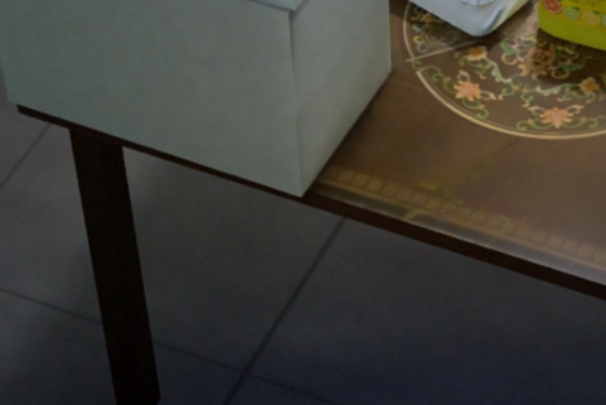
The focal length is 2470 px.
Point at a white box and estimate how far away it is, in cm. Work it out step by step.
Location: (56, 34)
Edge pixels: (5, 81), (389, 36)
Size in pixels = √((389 − 5)² + (81 − 36)²) = 387 px
Actual size ≈ 54.3 cm
Distance = focal length × actual size / size in pixels = 2470 × 54.3 / 387 = 346.6 cm
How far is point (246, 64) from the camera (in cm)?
321.6
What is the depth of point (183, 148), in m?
3.389
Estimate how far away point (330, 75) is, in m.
3.311
